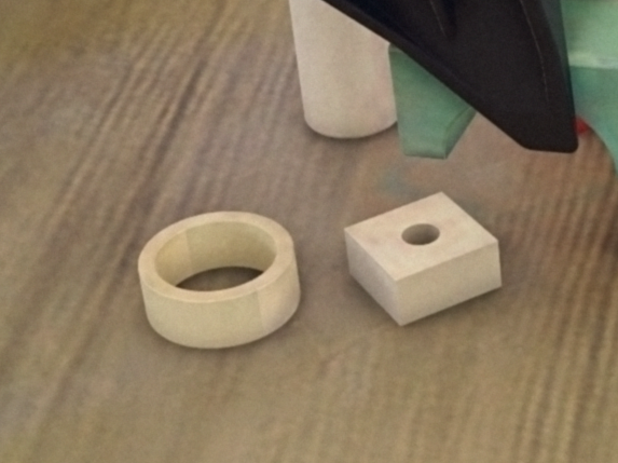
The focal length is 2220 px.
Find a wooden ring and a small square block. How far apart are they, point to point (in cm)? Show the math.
Wooden ring: at (167, 314), depth: about 56.0 cm
Small square block: at (426, 241), depth: about 57.4 cm
Gap in the image plane: about 6.8 cm
Depth gap = 57.4 - 56.0 = 1.4 cm
Distance = sqrt(gap in the image plane^2 + depth gap^2) = sqrt(6.8^2 + 1.4^2) = 6.9 cm
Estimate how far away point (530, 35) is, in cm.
45.8
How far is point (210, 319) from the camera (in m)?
0.556
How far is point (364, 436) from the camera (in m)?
0.525
